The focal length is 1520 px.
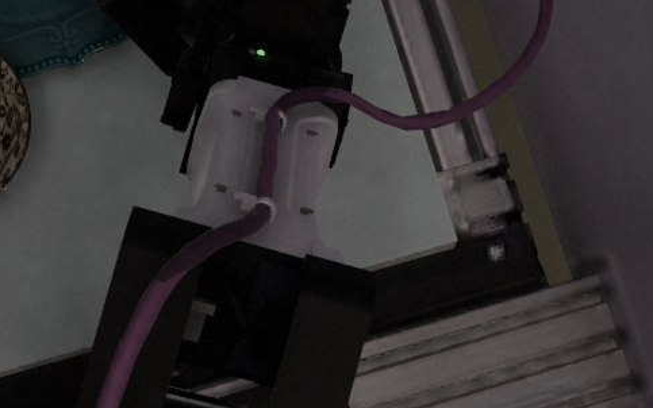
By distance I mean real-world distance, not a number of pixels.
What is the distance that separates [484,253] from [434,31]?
0.15 m

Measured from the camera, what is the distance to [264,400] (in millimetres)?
929

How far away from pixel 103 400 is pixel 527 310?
1.814 ft

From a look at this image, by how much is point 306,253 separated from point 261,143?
0.10m

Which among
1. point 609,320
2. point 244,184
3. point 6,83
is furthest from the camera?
point 609,320

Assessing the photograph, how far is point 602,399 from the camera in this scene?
0.99 metres

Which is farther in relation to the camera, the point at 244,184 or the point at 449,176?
the point at 449,176

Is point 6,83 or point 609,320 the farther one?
point 609,320

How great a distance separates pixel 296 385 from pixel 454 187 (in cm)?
49.3

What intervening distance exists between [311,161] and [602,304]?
1.309 ft

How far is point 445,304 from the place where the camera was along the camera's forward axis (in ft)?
3.26

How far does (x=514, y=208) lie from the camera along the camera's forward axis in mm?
1009

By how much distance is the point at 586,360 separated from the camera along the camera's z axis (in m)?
0.98

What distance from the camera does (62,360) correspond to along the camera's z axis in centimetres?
95.2

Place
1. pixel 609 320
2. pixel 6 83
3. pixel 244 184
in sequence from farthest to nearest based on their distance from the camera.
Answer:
1. pixel 609 320
2. pixel 6 83
3. pixel 244 184

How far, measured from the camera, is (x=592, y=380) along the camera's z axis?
98.2 centimetres

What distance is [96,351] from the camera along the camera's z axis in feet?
1.71

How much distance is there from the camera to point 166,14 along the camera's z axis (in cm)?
86.7

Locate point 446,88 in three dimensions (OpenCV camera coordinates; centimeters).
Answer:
(7.9, -7.6, 101.6)

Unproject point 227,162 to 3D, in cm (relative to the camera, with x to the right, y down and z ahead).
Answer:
(-4.0, -1.7, 61.6)

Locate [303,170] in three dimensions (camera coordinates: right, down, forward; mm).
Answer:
(-10, -14, 631)

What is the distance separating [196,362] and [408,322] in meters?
0.43
